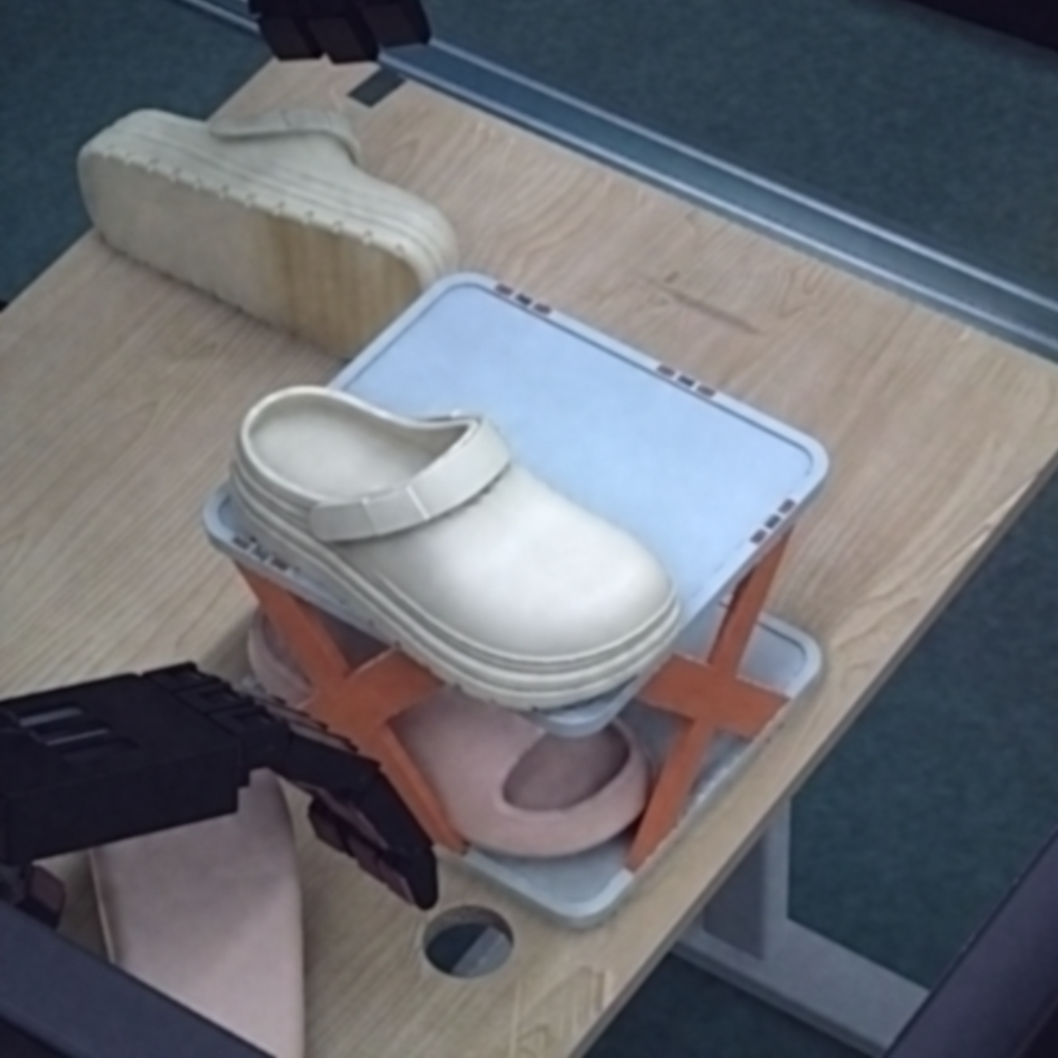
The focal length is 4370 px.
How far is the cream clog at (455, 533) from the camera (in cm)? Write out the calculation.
Physical size ≈ 11.5 cm
Edges: (383, 634), (511, 457)
Size in pixels = √((511 − 383)² + (634 − 457)²) = 218 px
Depth = focal length × physical size / size in pixels = 4370 × 11.5 / 218 = 230.5 cm
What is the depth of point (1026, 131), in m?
3.733
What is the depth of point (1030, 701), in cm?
329.5
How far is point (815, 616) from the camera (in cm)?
250.4
